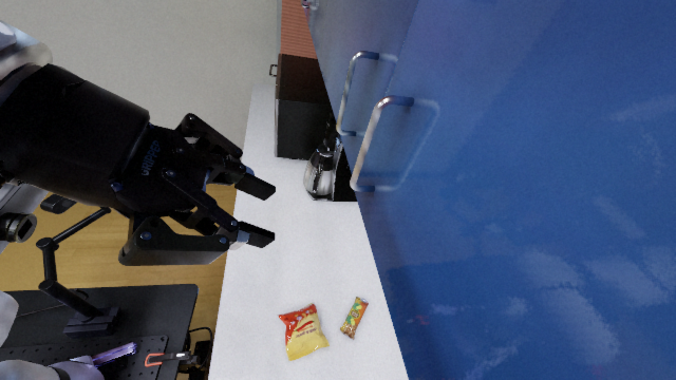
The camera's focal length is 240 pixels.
### How far does the camera sit from the packaged snack at (353, 314)?
Roughly 74.6 cm.

### How big is the depth gap between the steel coffee carafe at (317, 175) and the cupboard door at (319, 6)?
The steel coffee carafe at (317, 175) sits 30.0 cm further back.

### Does the point at (596, 138) or the point at (502, 53) sit farther from the camera?
The point at (502, 53) is further.

### How far is the packaged snack at (353, 314) away from the steel coffee carafe at (317, 175)?
Best guess: 49.5 cm.

### At what distance from the camera does the point at (391, 253) appear?
22.7 cm, roughly.

### How far off is the point at (120, 56) from the point at (607, 143)?
Around 209.9 cm.

